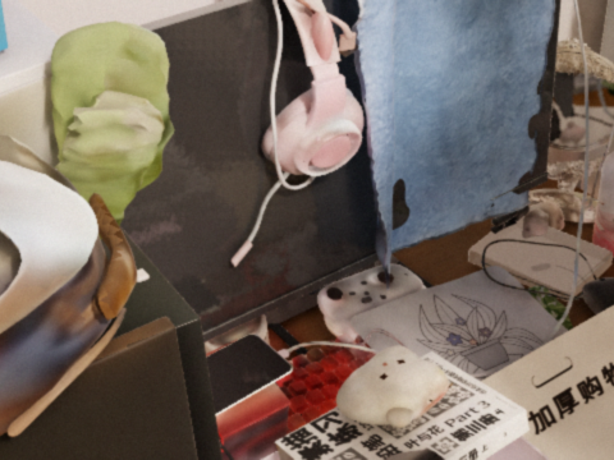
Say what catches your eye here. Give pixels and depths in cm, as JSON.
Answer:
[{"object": "blue towel", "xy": [447, 184], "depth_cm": 111.3}, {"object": "pink headset", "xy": [301, 143], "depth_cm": 90.5}]

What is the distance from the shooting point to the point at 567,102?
123.5 centimetres

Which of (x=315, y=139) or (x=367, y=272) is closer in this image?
(x=315, y=139)

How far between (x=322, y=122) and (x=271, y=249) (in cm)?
17.1

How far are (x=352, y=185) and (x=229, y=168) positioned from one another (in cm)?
15.9

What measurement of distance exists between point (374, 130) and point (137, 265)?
1.252 feet

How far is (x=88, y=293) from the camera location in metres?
0.521

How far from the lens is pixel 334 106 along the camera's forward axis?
0.889 meters

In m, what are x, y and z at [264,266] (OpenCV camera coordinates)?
(-0.044, 0.037, 1.015)

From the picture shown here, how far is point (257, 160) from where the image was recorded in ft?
3.119

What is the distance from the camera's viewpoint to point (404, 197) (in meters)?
1.094

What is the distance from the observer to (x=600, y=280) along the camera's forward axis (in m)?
1.161

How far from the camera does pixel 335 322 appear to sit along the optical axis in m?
1.110

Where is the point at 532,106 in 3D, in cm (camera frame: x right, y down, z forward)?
(26.2, -14.3, 115.1)

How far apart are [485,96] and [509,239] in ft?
0.699

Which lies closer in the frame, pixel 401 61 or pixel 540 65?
pixel 401 61

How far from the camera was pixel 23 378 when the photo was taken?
0.508 m

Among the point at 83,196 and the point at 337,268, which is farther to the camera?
the point at 337,268
